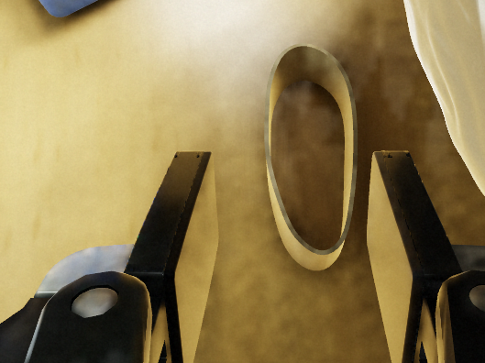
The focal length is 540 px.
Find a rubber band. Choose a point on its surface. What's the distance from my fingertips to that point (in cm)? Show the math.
Where the fingertips would meet: at (293, 193), depth ~ 10.8 cm
Rubber band: at (321, 72), depth ~ 14.6 cm
Ahead = object depth - fingertip depth = 14.6 - 10.8 = 3.8 cm
Right of the fingertips ~ 0.8 cm
Down from the fingertips ~ -2.9 cm
Distance = sqrt(ahead**2 + right**2 + down**2) = sqrt(3.8**2 + 0.8**2 + (-2.9)**2) = 4.8 cm
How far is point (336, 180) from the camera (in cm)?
14.3
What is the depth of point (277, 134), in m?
0.147
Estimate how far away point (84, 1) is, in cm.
15.3
